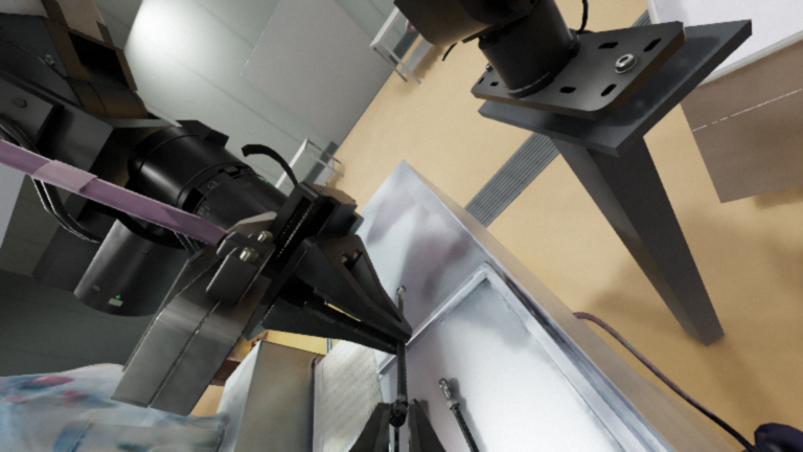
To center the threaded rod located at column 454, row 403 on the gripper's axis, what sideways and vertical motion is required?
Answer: Move 4.1 cm to the right and 6.0 cm down.
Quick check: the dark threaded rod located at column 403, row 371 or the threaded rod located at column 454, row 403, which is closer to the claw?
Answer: It would be the dark threaded rod.
